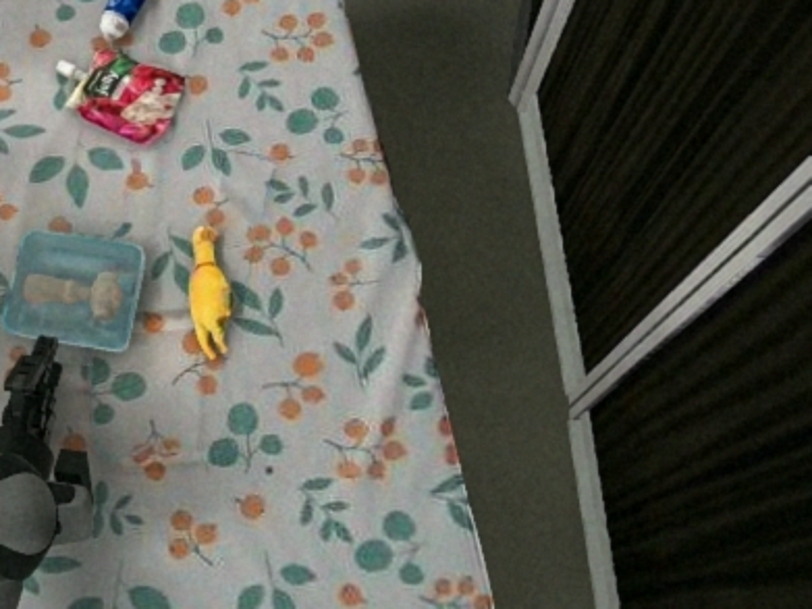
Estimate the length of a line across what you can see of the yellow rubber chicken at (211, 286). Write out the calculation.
True size ≈ 14.7 cm
Opposite edges: (211, 226), (211, 359)
Size in the image = 359 - 226 = 133 px
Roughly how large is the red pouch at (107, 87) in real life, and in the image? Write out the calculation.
True size ≈ 12.8 cm
Opposite edges: (72, 72), (172, 115)
Size in the image = √((172 - 72)² + (115 - 72)²) = 109 px
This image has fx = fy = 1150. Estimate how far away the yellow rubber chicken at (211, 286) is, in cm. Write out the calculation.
Distance from the camera = focal length · true size / size in the image = 1150 · 14.7 / 133 = 127.1 cm
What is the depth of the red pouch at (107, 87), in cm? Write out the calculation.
Distance from the camera = focal length · true size / size in the image = 1150 · 12.8 / 109 = 135.0 cm
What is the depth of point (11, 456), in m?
0.93
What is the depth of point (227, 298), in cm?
123.4
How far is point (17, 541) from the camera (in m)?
0.89
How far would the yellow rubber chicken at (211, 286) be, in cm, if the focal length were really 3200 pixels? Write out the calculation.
Distance from the camera = focal length · true size / size in the image = 3200 · 14.7 / 133 = 353.7 cm
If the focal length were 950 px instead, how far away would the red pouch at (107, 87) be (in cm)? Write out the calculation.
Distance from the camera = focal length · true size / size in the image = 950 · 12.8 / 109 = 111.6 cm
